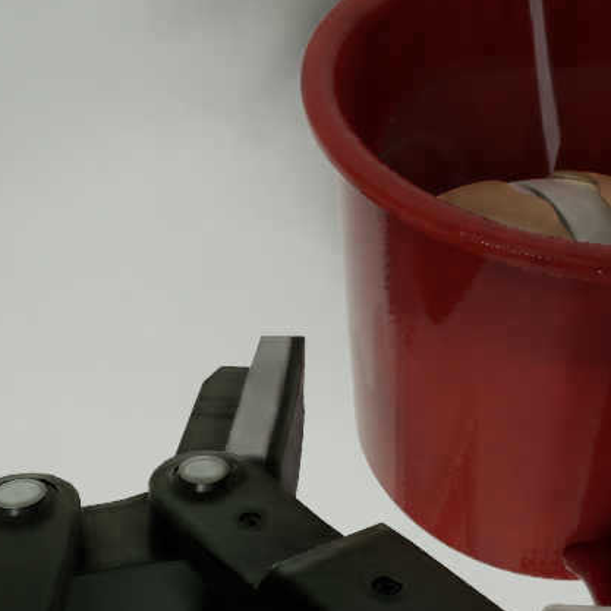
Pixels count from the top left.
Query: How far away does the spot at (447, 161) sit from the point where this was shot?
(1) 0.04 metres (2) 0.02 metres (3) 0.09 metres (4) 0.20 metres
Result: 4
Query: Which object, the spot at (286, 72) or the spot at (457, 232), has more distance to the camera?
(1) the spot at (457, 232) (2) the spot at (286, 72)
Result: 2
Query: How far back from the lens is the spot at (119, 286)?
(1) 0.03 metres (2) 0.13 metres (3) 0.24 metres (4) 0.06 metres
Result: 3
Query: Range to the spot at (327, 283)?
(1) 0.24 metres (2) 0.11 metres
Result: 1
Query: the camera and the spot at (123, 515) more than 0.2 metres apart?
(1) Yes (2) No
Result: 2
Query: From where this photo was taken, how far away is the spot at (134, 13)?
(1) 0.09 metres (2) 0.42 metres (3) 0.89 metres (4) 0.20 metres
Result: 4
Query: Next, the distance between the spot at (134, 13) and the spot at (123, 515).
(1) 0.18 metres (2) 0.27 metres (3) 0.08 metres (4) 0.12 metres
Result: 4
